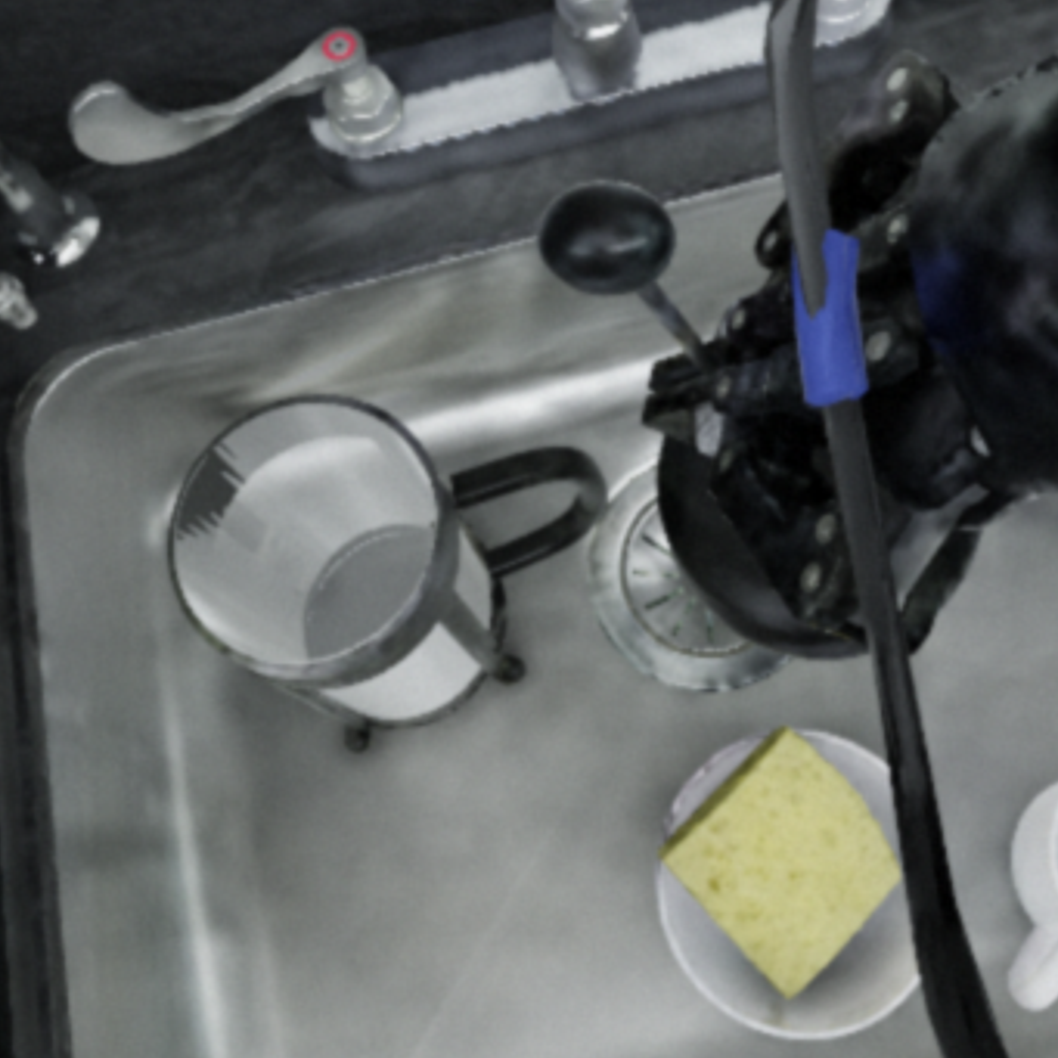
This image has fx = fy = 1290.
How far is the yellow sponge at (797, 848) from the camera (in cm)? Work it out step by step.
Physical size: about 7.8 cm
Edge pixels: (719, 927), (855, 791)
Apparent size = sqrt((855 - 719)^2 + (927 - 791)^2) = 192 px
Depth = focal length * physical size / apparent size = 1290 * 7.8 / 192 = 52.4 cm
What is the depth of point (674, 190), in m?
0.544
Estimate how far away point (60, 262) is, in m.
0.540
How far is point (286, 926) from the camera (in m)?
0.578
